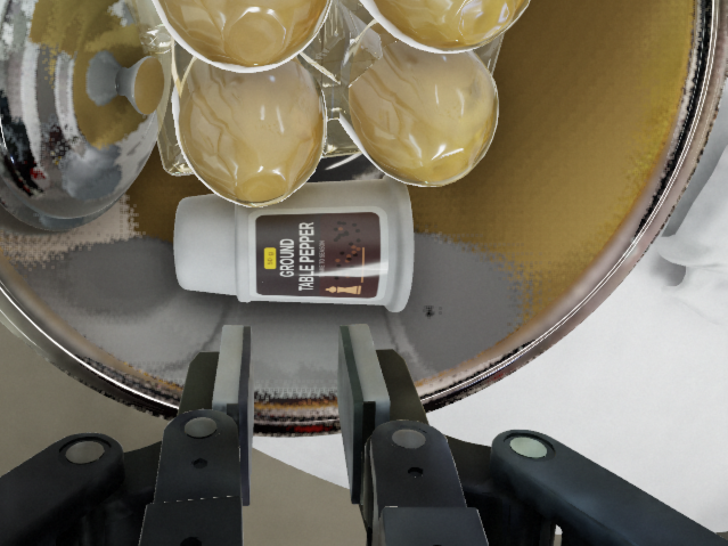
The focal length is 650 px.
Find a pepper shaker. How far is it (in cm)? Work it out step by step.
Location: (374, 229)
Endpoints: (174, 243), (413, 243)
Span in pixels = 413 - 174 = 239 px
Physical span ≈ 6.9 cm
Distance = focal length × physical span / span in pixels = 650 × 6.9 / 239 = 18.8 cm
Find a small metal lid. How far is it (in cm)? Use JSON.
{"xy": [57, 90], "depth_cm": 15.3}
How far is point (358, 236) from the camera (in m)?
0.188
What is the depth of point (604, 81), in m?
0.188
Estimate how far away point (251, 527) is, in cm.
137.9
